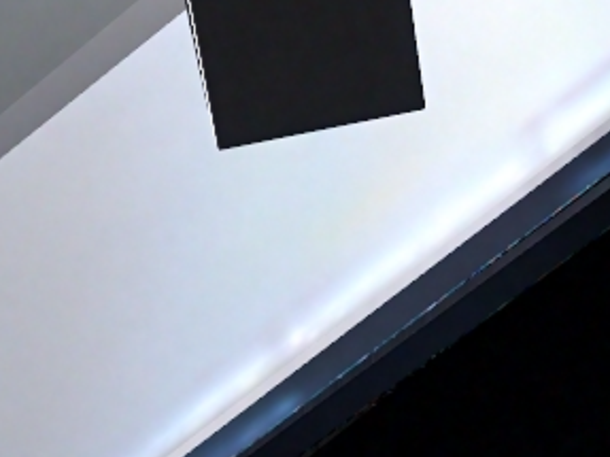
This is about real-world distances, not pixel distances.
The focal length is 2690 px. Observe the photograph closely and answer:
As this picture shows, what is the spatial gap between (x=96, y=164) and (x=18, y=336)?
0.05 metres

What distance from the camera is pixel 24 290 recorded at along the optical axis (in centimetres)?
53.4

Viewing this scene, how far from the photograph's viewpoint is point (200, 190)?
51.5cm

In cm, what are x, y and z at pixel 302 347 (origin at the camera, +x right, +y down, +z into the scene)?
(0.0, 2.0, 45.4)

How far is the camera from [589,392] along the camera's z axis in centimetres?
46.6

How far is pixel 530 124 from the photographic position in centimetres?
45.5

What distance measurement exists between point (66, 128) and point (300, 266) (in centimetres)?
11.5

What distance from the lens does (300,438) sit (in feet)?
1.51

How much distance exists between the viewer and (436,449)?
1.527ft

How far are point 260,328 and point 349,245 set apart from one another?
0.02 meters

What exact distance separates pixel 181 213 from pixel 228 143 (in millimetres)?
151

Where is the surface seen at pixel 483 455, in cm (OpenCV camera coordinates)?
(3.1, 3.9, 46.8)

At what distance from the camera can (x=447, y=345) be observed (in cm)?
45.6

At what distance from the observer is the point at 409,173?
0.47 meters

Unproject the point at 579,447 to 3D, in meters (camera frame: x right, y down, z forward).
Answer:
(0.048, 0.038, 0.471)

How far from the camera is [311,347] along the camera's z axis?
453 millimetres
